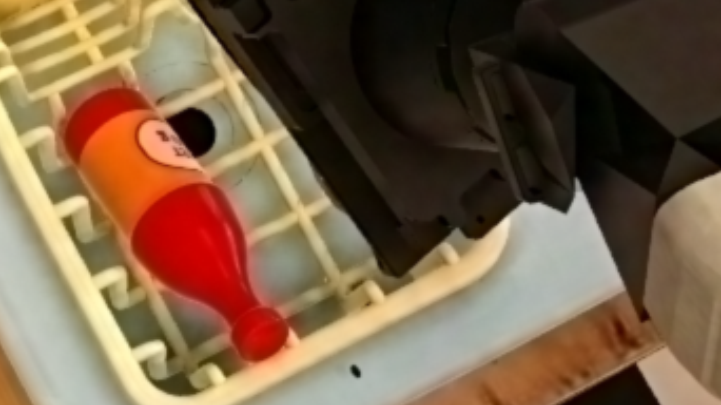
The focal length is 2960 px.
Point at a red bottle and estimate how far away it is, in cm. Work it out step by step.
Location: (205, 235)
Edge pixels: (134, 257), (227, 196)
Apparent size = √((227 − 134)² + (257 − 196)²) = 111 px
Real size ≈ 3.5 cm
Distance from the camera = focal length × real size / apparent size = 2960 × 3.5 / 111 = 93.3 cm
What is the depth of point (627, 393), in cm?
162.0
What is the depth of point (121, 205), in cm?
92.6
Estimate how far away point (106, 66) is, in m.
0.961
